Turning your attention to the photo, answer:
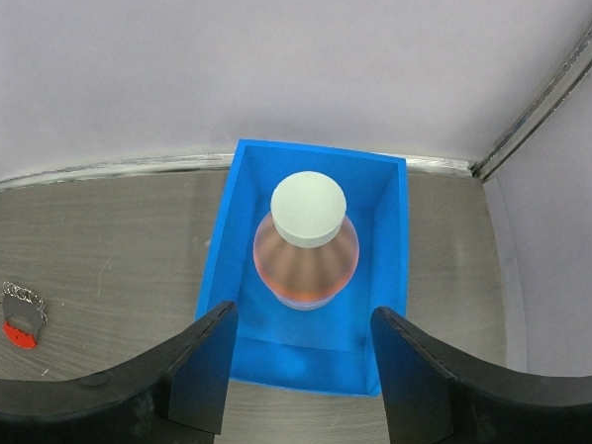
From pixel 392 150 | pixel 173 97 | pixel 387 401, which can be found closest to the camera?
pixel 387 401

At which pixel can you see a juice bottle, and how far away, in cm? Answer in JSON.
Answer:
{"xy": [320, 238], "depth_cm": 12.9}

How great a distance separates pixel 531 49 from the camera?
0.185 meters

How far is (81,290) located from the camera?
309 millimetres

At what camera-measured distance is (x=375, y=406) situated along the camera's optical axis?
257 mm

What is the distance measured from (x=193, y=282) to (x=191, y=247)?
0.044 m

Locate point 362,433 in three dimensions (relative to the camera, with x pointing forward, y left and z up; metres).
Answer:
(0.245, -0.074, -0.240)

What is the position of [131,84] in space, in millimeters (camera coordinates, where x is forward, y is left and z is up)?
(266, 199, 166)

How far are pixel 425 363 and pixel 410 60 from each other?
0.289m

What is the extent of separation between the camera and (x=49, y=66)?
206 mm

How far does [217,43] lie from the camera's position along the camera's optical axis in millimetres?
230

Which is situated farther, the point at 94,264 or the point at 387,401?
the point at 94,264

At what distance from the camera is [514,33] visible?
0.175 meters

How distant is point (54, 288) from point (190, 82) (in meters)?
0.365

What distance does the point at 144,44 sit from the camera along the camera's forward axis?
0.217 m

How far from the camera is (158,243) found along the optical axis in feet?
1.094

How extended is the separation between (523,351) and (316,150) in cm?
39.8

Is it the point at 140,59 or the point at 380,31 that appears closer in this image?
the point at 380,31
